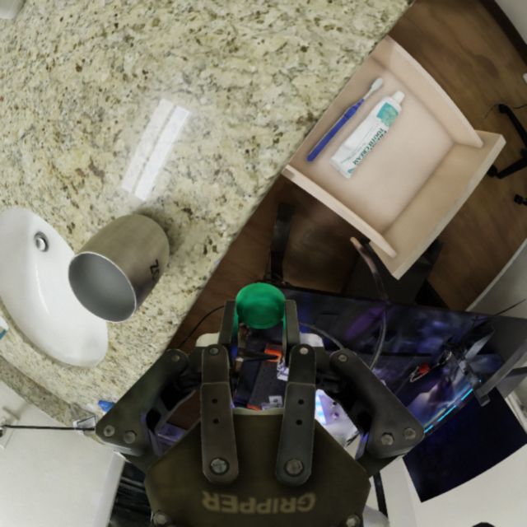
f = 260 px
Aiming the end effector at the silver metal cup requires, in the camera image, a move up.
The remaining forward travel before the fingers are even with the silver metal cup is 4 centimetres.
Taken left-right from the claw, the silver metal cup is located 12 centimetres to the left.
